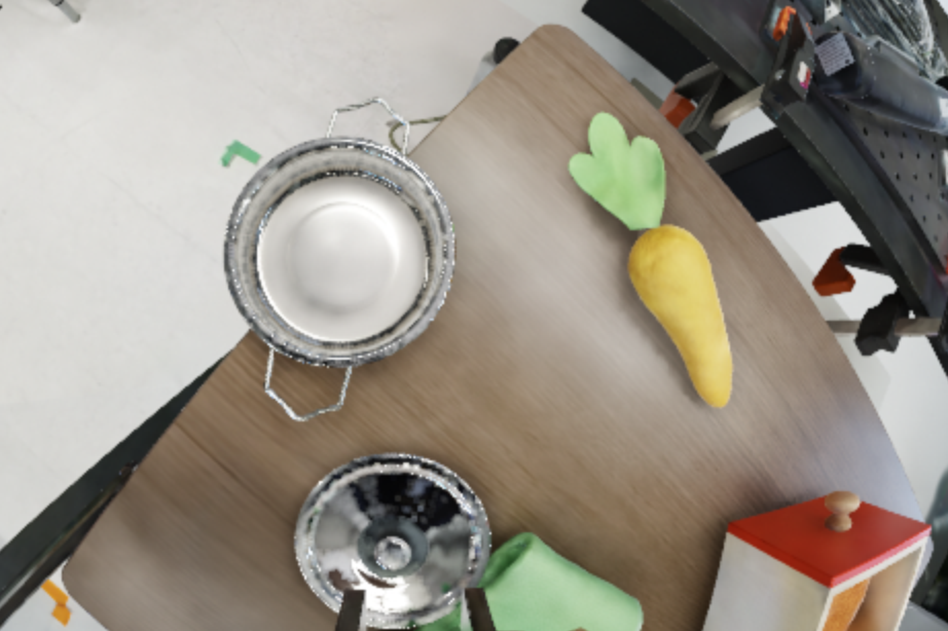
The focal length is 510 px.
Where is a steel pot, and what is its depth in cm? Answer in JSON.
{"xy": [346, 268], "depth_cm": 23.8}
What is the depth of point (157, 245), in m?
0.925
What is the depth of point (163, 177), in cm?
92.8
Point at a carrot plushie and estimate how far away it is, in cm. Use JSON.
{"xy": [687, 292], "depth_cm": 21.5}
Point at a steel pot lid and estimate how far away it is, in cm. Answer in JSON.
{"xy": [354, 533], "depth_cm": 23.3}
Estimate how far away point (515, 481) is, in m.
0.244
